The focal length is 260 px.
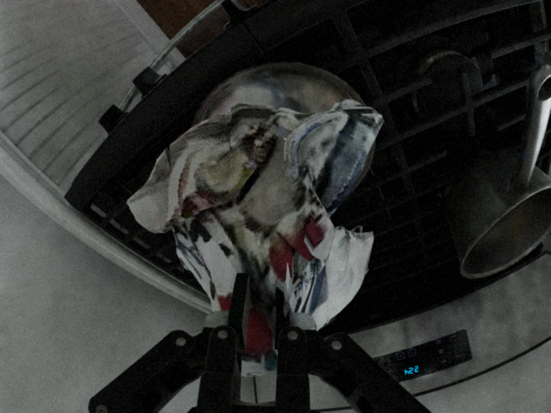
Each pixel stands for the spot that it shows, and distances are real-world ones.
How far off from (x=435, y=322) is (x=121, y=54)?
113.8cm

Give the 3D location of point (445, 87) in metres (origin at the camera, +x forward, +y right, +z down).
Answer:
(0.235, 0.201, -0.141)

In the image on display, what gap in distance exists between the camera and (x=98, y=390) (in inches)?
11.97

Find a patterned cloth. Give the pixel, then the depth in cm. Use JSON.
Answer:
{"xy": [232, 205], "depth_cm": 15.5}

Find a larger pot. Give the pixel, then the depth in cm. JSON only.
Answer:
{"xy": [488, 236], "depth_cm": 32.9}

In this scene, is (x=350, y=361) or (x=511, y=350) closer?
(x=350, y=361)

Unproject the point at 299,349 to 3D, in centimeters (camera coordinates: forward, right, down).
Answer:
(9.3, 1.0, 5.8)

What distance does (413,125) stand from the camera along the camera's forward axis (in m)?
0.245

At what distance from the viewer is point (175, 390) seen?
9.1 centimetres

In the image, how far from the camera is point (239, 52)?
0.193 m

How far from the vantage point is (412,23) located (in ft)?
0.693

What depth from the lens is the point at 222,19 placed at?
0.871 metres

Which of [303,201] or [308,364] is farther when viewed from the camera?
[303,201]

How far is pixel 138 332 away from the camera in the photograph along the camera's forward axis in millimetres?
444

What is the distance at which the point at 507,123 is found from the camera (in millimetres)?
222

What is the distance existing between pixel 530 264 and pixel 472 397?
1.077 feet

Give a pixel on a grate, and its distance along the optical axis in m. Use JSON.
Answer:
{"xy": [272, 31], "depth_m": 0.181}

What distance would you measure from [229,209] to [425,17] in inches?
11.82

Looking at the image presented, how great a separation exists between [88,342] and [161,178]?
424 millimetres

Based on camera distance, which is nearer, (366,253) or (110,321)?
(366,253)
